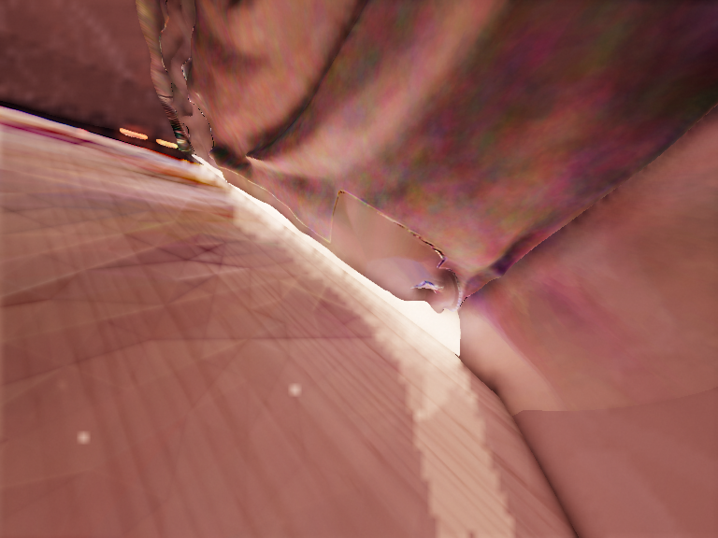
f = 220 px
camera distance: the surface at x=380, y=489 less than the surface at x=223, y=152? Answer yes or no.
Yes
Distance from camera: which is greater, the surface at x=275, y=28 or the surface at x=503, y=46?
The surface at x=275, y=28
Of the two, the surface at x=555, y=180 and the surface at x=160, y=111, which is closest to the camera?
The surface at x=555, y=180
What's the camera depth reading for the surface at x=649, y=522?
3 in
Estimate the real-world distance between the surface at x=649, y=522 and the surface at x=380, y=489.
4 in
